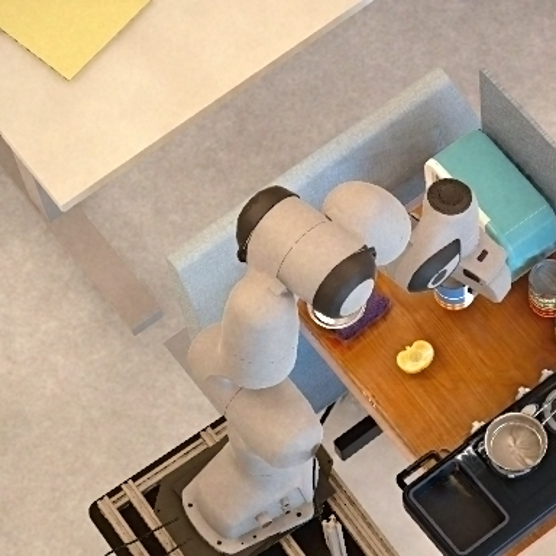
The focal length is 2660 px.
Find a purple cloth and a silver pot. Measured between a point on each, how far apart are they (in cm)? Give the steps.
Purple cloth: pixel (369, 313), depth ≈ 435.8 cm
Silver pot: pixel (521, 440), depth ≈ 420.3 cm
Gap in the image plane ≈ 31.2 cm
Depth gap = 435.8 - 420.3 = 15.5 cm
Distance = √(gap in the image plane² + depth gap²) = √(31.2² + 15.5²) = 34.8 cm
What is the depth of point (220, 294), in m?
4.422
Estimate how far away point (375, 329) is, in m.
4.359
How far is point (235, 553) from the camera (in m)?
4.191
